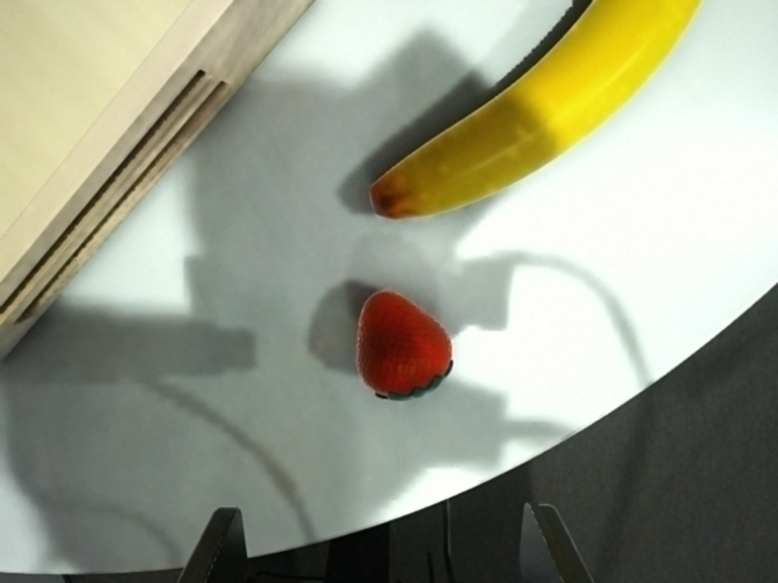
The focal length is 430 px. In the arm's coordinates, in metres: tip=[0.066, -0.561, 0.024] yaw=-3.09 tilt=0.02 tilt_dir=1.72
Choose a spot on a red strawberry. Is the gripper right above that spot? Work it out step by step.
Red strawberry: at (397, 371)
Going straight down, the gripper lands at: (386, 387)
Gap right in the image ≈ 0.004 m
Gap up in the image ≈ 0.009 m
Image right, in the arm's axes = (cos(yaw), sin(yaw)) = (cos(-3.09), sin(-3.09)) = (-0.999, -0.052)
Image up, in the arm's axes = (-sin(yaw), cos(yaw)) = (0.052, -0.999)
Move = gap right × image right + gap up × image up = 0.004 × (-0.999, -0.052) + 0.009 × (0.052, -0.999) = (-0.004, -0.009) m
Goal = tip + move = (0.066, -0.561) + (-0.004, -0.009) = (0.062, -0.570) m
Length of the move = √((-0.004)² + (-0.009)²) = 0.010 m
Lined up (within 0.02 m)? 0.010 < 0.02, so yes
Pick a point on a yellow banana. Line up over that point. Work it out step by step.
Yellow banana: at (629, 60)
Going straight down, the gripper lands at: (386, 387)
Gap right in the image ≈ 0.087 m
Gap up in the image ≈ 0.127 m
Image right, in the arm's axes = (cos(yaw), sin(yaw)) = (cos(-3.09), sin(-3.09)) = (-0.999, -0.052)
Image up, in the arm's axes = (-sin(yaw), cos(yaw)) = (0.052, -0.999)
Move = gap right × image right + gap up × image up = 0.087 × (-0.999, -0.052) + 0.127 × (0.052, -0.999) = (-0.080, -0.131) m
Goal = tip + move = (0.066, -0.561) + (-0.080, -0.131) = (-0.014, -0.692) m
Length of the move = √((-0.080)² + (-0.131)²) = 0.153 m
Lined up before moving (within 0.02 m)? 0.153 ≥ 0.02, so no
